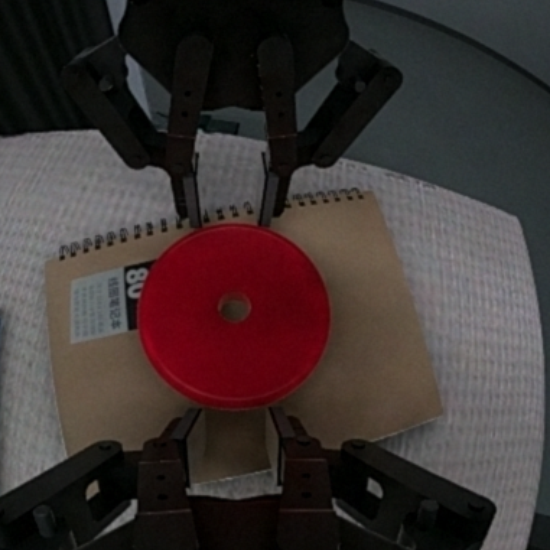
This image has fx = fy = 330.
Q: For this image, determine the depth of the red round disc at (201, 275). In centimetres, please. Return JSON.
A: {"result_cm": 15.9}
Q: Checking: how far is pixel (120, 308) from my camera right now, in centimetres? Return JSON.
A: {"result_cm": 16.2}
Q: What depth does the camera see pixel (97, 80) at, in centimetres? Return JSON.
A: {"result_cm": 9.9}
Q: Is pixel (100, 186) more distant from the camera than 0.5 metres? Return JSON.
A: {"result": false}
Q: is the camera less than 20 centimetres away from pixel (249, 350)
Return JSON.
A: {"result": true}
